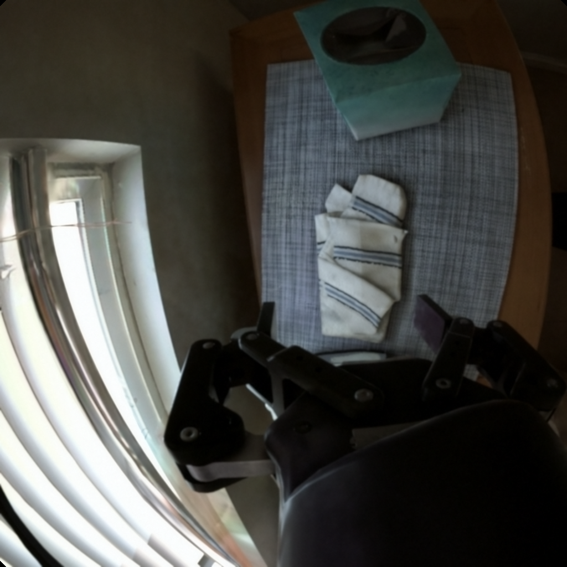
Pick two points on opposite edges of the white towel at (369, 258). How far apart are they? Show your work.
True span: about 10.5 cm
Edge pixels: (317, 260), (401, 257)
Span in the image = sqrt((401 - 317)^2 + (260 - 257)^2) = 84 px
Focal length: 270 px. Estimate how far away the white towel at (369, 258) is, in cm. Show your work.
Distance from the camera = focal length * true span / span in the image = 270 * 10.5 / 84 = 33.8 cm
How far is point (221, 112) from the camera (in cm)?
42.8
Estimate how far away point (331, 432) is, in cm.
6.5
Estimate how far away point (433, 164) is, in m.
0.27
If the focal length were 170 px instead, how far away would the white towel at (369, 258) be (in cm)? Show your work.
Distance from the camera = focal length * true span / span in the image = 170 * 10.5 / 84 = 21.2 cm
